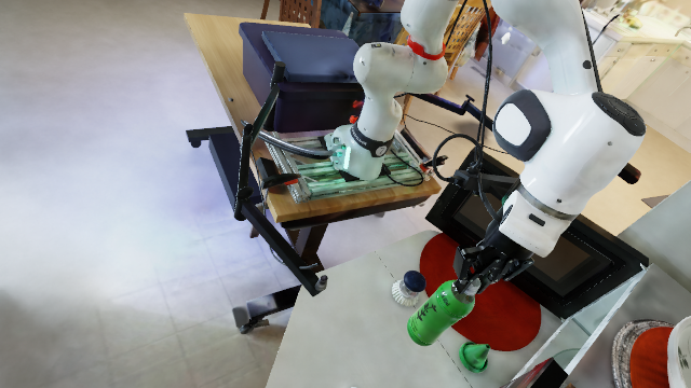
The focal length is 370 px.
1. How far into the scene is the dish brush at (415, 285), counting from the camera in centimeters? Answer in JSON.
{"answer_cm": 87.5}
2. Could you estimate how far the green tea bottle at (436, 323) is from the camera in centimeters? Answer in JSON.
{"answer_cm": 67.1}
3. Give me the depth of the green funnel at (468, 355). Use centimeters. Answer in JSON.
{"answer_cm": 85.4}
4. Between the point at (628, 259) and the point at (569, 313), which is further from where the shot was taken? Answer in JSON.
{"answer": "point at (569, 313)"}
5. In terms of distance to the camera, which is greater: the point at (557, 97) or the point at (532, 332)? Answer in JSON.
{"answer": "point at (532, 332)"}
